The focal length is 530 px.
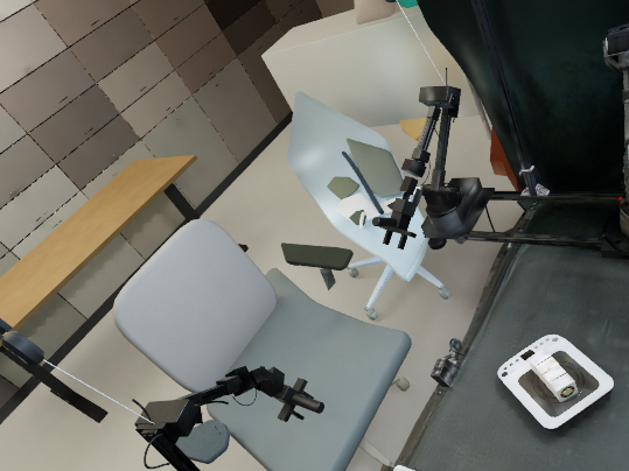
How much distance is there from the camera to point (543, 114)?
1.245 m

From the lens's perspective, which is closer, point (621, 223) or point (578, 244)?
point (621, 223)

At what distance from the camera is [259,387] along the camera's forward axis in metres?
1.144

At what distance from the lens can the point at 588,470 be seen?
0.852 metres

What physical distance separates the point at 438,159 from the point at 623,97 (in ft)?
1.837

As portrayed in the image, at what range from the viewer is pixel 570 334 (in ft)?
3.489

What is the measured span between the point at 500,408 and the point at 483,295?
0.318 m

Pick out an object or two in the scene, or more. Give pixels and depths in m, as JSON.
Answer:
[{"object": "white stove", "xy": [559, 348], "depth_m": 1.012}]

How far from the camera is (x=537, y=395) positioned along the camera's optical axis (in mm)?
960

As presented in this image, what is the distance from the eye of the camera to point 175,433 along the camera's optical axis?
2.861 feet

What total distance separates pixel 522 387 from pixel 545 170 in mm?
636

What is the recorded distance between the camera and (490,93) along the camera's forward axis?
1.327 meters

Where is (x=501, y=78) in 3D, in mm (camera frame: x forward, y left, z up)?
(1228, -443, 370)

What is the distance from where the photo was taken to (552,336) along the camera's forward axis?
104.8cm

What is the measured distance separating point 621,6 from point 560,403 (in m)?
0.790

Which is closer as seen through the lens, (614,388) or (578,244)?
(614,388)

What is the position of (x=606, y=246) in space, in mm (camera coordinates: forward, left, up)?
(1141, -659, -25)

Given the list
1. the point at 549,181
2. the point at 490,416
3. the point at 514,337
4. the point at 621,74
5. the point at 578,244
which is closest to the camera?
the point at 621,74
